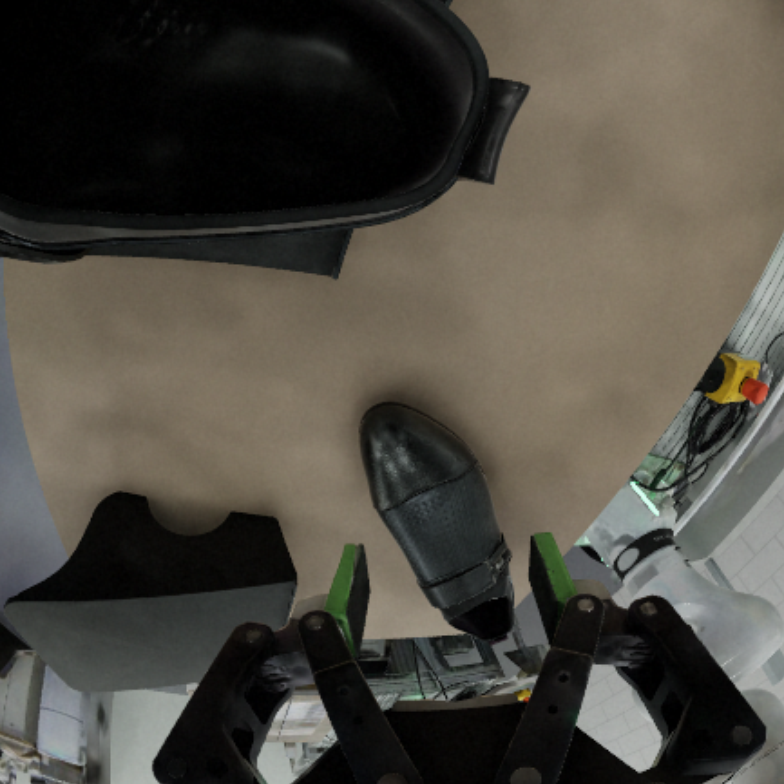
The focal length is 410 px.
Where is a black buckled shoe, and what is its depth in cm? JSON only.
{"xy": [424, 511], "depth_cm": 29.5}
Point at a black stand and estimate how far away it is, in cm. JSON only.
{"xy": [158, 585], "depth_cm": 23.1}
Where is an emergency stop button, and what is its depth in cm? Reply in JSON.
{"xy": [734, 370], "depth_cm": 51.2}
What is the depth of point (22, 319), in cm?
16.2
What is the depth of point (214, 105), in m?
0.07
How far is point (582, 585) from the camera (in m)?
0.12
